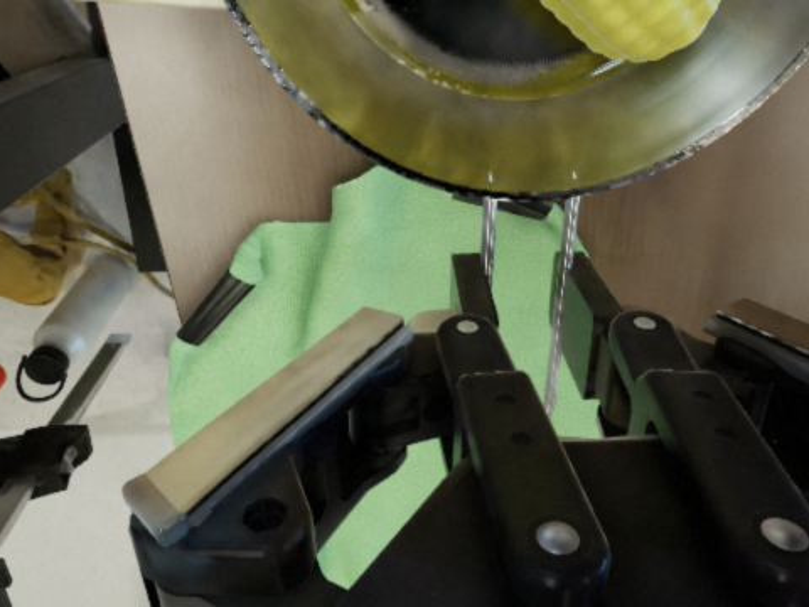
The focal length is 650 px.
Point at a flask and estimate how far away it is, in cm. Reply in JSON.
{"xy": [112, 273], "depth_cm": 101.5}
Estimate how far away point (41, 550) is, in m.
1.36
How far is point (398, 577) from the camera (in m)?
0.08
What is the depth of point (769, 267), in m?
0.36
